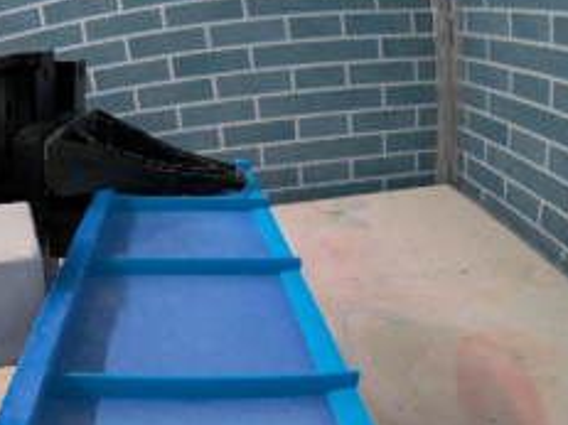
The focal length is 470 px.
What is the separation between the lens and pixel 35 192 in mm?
144

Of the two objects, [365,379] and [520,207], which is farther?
[520,207]

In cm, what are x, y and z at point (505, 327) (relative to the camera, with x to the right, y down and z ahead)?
(22.5, 10.9, 43.1)

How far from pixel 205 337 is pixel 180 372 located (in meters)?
0.012

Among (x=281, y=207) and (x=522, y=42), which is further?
(x=281, y=207)

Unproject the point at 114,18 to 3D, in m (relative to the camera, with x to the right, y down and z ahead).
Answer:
(-0.246, -0.302, 0.649)

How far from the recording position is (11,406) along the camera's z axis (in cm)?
5.7

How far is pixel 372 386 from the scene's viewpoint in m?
0.376

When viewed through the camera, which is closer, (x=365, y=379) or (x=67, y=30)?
(x=365, y=379)

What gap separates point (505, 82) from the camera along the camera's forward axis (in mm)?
636

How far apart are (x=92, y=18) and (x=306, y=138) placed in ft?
1.288

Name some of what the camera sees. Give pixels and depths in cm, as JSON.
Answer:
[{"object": "blue bin", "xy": [148, 404], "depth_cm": 7.3}]

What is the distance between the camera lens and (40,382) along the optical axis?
0.064 m

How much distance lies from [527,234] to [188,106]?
0.547m

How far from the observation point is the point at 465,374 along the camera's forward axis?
0.379 m

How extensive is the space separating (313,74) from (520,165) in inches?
13.68

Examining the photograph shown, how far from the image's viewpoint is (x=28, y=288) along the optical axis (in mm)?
88

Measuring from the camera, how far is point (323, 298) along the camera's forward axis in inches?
19.79
